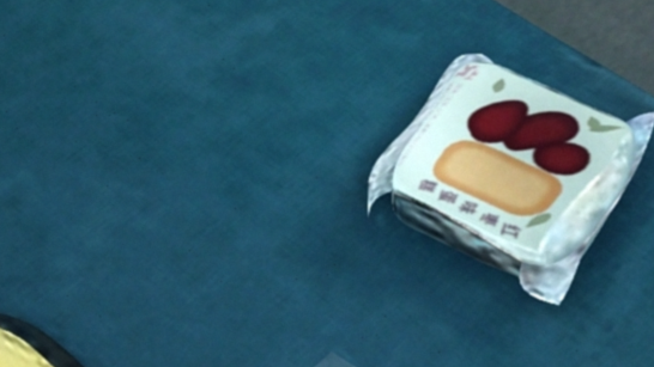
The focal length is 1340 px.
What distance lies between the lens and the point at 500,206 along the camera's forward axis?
525 millimetres

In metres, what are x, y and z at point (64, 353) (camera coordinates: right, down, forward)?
(-0.104, 0.067, 0.531)

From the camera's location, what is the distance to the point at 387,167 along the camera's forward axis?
0.560 metres

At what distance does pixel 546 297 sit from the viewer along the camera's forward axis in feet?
1.658

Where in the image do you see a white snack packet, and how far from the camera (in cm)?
[552, 159], 53.5 cm

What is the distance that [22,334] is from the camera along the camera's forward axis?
0.538 metres

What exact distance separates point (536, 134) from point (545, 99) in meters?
0.020

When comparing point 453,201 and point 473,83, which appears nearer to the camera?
point 453,201

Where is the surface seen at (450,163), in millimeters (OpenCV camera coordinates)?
(50, -8, 539)

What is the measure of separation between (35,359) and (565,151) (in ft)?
0.745

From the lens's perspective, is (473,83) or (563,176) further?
(473,83)

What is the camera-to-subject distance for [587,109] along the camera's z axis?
552 millimetres

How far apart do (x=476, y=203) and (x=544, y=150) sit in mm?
38

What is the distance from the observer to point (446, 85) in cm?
58.5

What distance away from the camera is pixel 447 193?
0.532m

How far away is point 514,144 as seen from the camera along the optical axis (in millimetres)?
542
